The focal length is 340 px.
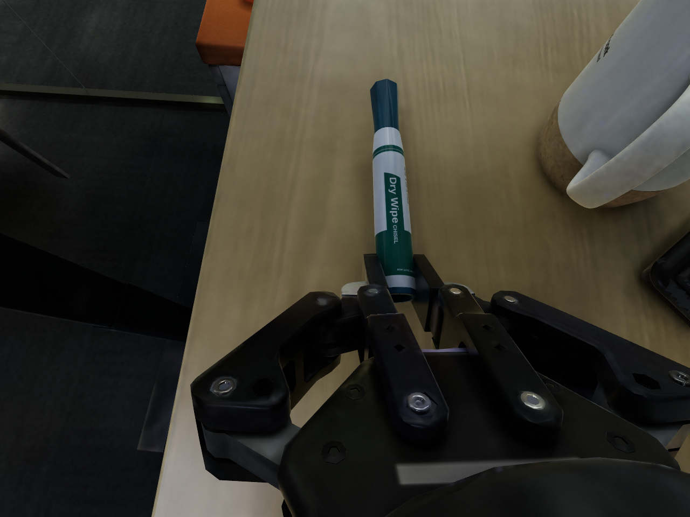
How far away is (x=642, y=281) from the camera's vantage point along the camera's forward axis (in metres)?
0.210

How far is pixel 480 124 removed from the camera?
245 mm

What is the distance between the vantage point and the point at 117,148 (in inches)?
44.45

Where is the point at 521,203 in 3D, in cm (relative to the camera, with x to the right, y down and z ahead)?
(11.7, -3.7, 22.6)

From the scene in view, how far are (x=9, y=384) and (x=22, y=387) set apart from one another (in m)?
0.037

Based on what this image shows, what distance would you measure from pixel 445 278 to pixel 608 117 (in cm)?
11.6

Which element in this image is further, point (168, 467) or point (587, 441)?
point (168, 467)

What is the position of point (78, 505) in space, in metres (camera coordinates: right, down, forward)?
(-0.641, 0.595, 0.818)

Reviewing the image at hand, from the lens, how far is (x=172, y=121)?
1.168 meters

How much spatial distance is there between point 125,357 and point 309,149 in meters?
0.961

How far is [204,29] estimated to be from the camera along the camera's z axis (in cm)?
56.2

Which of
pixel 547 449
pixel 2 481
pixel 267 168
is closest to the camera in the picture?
pixel 547 449

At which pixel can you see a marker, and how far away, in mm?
(391, 177), 175 mm

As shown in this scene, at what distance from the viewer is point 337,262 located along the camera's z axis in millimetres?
210

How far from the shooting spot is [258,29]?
0.268 metres

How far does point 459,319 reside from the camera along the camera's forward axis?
0.106 m

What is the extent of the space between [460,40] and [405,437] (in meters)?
0.300

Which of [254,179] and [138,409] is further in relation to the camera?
[138,409]
